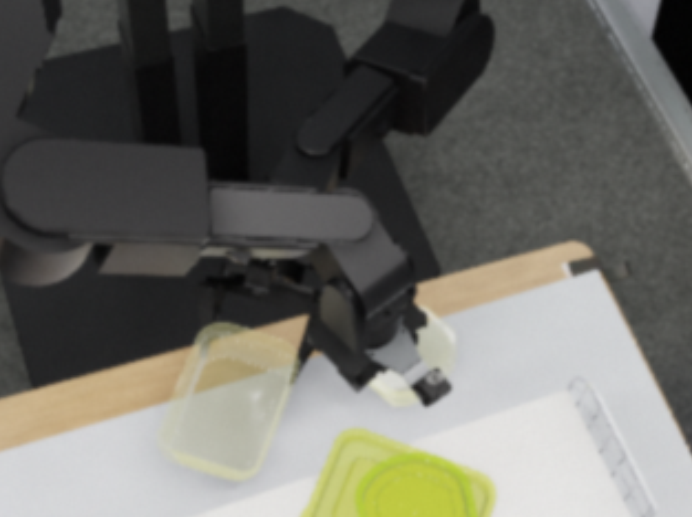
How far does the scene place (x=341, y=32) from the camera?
246.5 centimetres

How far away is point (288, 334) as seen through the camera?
1439 millimetres

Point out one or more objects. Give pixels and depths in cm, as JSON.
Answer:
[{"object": "rectangular clear container", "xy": [242, 381], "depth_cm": 134.8}]

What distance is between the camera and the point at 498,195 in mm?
2298

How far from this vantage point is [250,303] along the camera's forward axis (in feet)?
6.125

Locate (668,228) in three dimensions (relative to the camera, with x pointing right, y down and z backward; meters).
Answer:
(0.568, -0.052, -2.284)

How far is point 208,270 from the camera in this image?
6.205 feet

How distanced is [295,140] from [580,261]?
380 millimetres

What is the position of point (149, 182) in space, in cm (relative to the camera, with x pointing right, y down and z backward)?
(-15.7, -6.0, -105.4)

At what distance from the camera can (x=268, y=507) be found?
1.102m

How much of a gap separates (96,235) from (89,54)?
1.114 meters

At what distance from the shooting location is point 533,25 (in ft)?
8.210

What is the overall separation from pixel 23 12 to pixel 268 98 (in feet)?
3.234

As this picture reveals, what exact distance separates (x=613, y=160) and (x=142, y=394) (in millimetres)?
1232

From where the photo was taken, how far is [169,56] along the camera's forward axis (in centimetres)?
163.6
